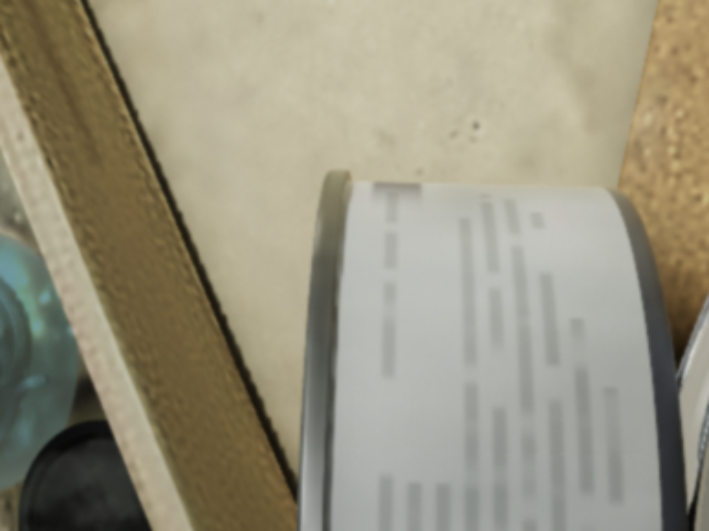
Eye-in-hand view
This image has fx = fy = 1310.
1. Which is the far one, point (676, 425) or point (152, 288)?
Point (152, 288).
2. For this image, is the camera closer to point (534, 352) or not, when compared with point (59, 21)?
Yes.
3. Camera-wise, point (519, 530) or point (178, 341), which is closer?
Point (519, 530).
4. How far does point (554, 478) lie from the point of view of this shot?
11.3 cm.
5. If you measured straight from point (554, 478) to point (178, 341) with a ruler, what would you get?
12.3 cm.
